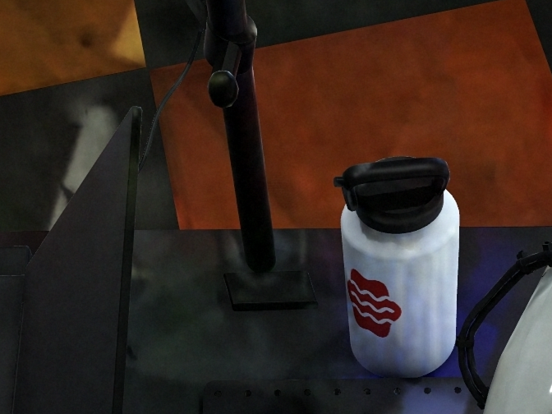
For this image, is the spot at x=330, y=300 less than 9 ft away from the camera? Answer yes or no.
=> Yes
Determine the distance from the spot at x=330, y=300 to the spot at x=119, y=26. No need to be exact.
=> 4 ft
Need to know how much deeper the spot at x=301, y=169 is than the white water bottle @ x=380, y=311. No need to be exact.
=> 4 ft
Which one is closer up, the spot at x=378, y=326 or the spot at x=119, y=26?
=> The spot at x=378, y=326
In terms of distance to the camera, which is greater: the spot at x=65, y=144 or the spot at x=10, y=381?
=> The spot at x=65, y=144
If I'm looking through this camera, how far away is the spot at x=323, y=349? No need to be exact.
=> 5 ft
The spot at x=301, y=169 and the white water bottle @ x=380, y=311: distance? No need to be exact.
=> 4 ft
